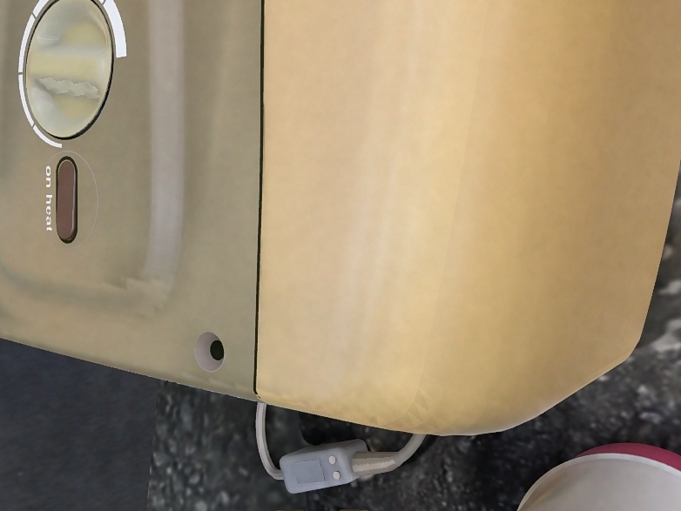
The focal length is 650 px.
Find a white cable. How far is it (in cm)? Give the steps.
Pixel: (347, 454)
Opposite edges: (350, 440), (358, 477)
Size in the image = √((358 − 350)² + (477 − 440)²) = 38 px
True size ≈ 3.5 cm
Depth = focal length × true size ÷ size in the image = 650 × 3.5 ÷ 38 = 59.9 cm
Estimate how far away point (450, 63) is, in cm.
18.4
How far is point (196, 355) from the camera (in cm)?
23.0
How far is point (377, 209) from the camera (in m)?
0.191
